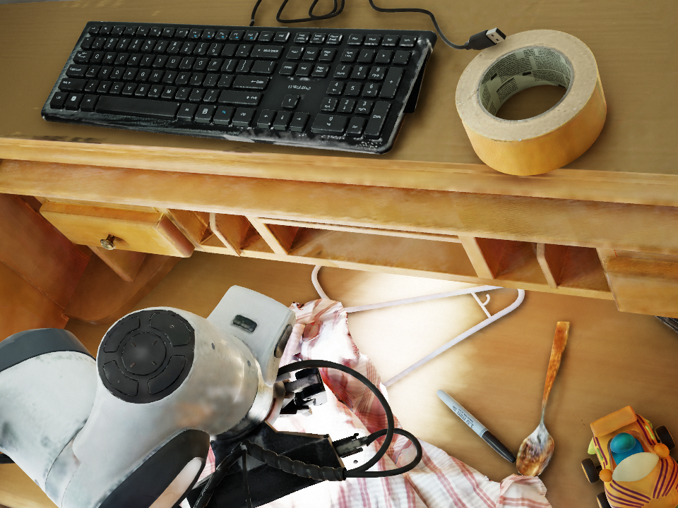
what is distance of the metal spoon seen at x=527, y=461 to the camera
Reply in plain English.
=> That's 110.7 cm.
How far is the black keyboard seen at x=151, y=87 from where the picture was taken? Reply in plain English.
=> It's 102.5 cm away.
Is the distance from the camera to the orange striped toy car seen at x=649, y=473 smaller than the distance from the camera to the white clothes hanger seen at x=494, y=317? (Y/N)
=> Y
